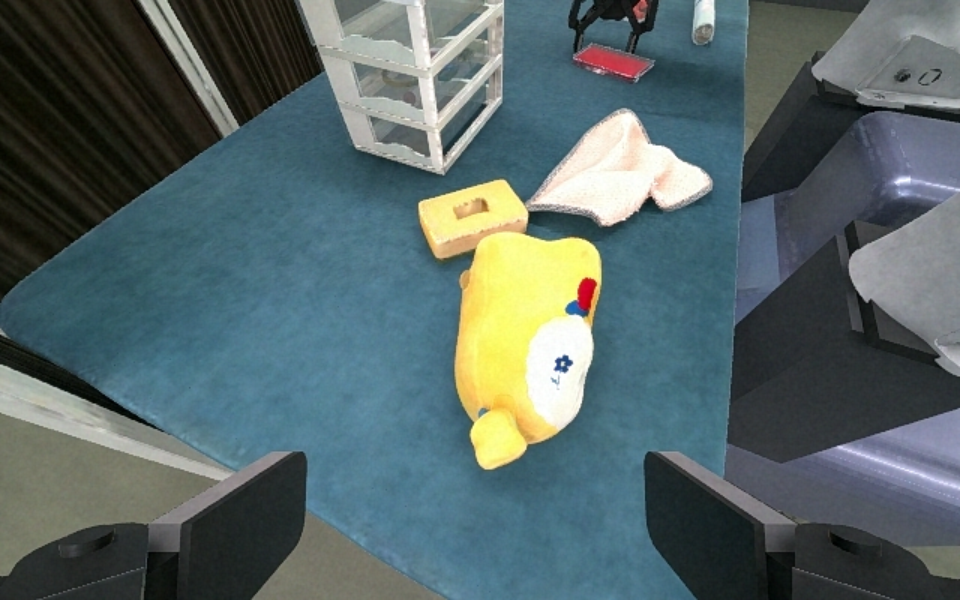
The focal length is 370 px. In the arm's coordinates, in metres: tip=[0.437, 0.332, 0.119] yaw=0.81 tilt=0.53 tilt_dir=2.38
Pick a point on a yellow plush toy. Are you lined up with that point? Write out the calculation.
Yellow plush toy: pixel (525, 354)
Where the gripper would land: (478, 528)
Error right in the picture ≈ 0.030 m
Error up in the picture ≈ 0.089 m
Picture right, in the arm's axes = (cos(yaw), sin(yaw)) = (cos(0.81), sin(0.81)) = (0.689, 0.724)
Picture up, in the arm's axes = (-sin(yaw), cos(yaw)) = (-0.724, 0.689)
Move = error right × picture right + error up × picture up = 0.030 × (0.689, 0.724) + 0.089 × (-0.724, 0.689) = (-0.044, 0.083) m
New position = tip + move = (0.437, 0.332) + (-0.044, 0.083) = (0.393, 0.415) m
Distance to move = √((-0.044)² + 0.083²) = 0.094 m
Lined up (within 0.02 m)? 0.094 ≥ 0.02, so no
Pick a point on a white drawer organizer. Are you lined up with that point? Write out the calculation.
White drawer organizer: pixel (423, 119)
Where the gripper would land: (478, 528)
Error right in the picture ≈ -0.066 m
Error up in the picture ≈ 0.407 m
Picture right, in the arm's axes = (cos(yaw), sin(yaw)) = (cos(0.81), sin(0.81)) = (0.689, 0.724)
Picture up, in the arm's axes = (-sin(yaw), cos(yaw)) = (-0.724, 0.689)
Move = error right × picture right + error up × picture up = -0.066 × (0.689, 0.724) + 0.407 × (-0.724, 0.689) = (-0.340, 0.233) m
New position = tip + move = (0.437, 0.332) + (-0.340, 0.233) = (0.097, 0.565) m
Distance to move = √((-0.340)² + 0.233²) = 0.412 m
Lined up (within 0.02 m)? 0.412 ≥ 0.02, so no
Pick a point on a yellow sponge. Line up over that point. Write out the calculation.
Yellow sponge: pixel (483, 204)
Where the gripper would land: (478, 528)
Error right in the picture ≈ 0.005 m
Error up in the picture ≈ 0.308 m
Picture right, in the arm's axes = (cos(yaw), sin(yaw)) = (cos(0.81), sin(0.81)) = (0.689, 0.724)
Picture up, in the arm's axes = (-sin(yaw), cos(yaw)) = (-0.724, 0.689)
Move = error right × picture right + error up × picture up = 0.005 × (0.689, 0.724) + 0.308 × (-0.724, 0.689) = (-0.220, 0.216) m
New position = tip + move = (0.437, 0.332) + (-0.220, 0.216) = (0.217, 0.548) m
Distance to move = √((-0.220)² + 0.216²) = 0.308 m
Lined up already (within 0.02 m)? 0.308 ≥ 0.02, so no
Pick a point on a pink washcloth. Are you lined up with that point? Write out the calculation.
Pink washcloth: pixel (587, 174)
Where the gripper would land: (478, 528)
Error right in the picture ≈ 0.131 m
Error up in the picture ≈ 0.363 m
Picture right, in the arm's axes = (cos(yaw), sin(yaw)) = (cos(0.81), sin(0.81)) = (0.689, 0.724)
Picture up, in the arm's axes = (-sin(yaw), cos(yaw)) = (-0.724, 0.689)
Move = error right × picture right + error up × picture up = 0.131 × (0.689, 0.724) + 0.363 × (-0.724, 0.689) = (-0.173, 0.345) m
New position = tip + move = (0.437, 0.332) + (-0.173, 0.345) = (0.264, 0.677) m
Distance to move = √((-0.173)² + 0.345²) = 0.386 m
Lined up (within 0.02 m)? 0.386 ≥ 0.02, so no
